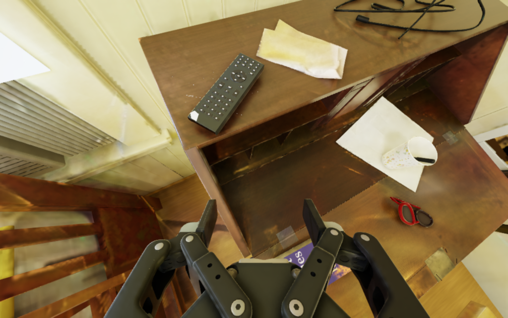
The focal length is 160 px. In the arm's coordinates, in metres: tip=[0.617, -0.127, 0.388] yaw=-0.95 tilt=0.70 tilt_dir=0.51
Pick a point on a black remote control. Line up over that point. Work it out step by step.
Black remote control: pixel (219, 107)
Spot straight below the gripper: (246, 206)
Gap right in the image ~ -0.057 m
Gap up in the image ~ 0.143 m
Image right, in the arm's axes = (cos(yaw), sin(yaw)) = (cos(-0.95), sin(-0.95)) = (0.582, -0.813)
Image up, in the arm's axes = (-sin(yaw), cos(yaw)) = (0.813, 0.582)
Move = gap right * image right + gap up * image up = -0.057 * (0.582, -0.813) + 0.143 * (0.813, 0.582) = (0.083, 0.130) m
New position = tip + move = (0.617, -0.127) + (0.083, 0.130) = (0.700, 0.003) m
Length of the move = sqrt(0.083**2 + 0.130**2) = 0.154 m
Already lined up (within 0.02 m)? 0.154 >= 0.02, so no
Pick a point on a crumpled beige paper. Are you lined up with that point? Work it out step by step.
Crumpled beige paper: pixel (296, 47)
Spot straight below the gripper: (246, 206)
Gap right in the image ~ 0.091 m
Gap up in the image ~ 0.311 m
Image right, in the arm's axes = (cos(yaw), sin(yaw)) = (cos(-0.95), sin(-0.95)) = (0.582, -0.813)
Image up, in the arm's axes = (-sin(yaw), cos(yaw)) = (0.813, 0.582)
Move = gap right * image right + gap up * image up = 0.091 * (0.582, -0.813) + 0.311 * (0.813, 0.582) = (0.306, 0.107) m
New position = tip + move = (0.617, -0.127) + (0.306, 0.107) = (0.923, -0.020) m
Length of the move = sqrt(0.306**2 + 0.107**2) = 0.324 m
Lined up (within 0.02 m)? 0.324 >= 0.02, so no
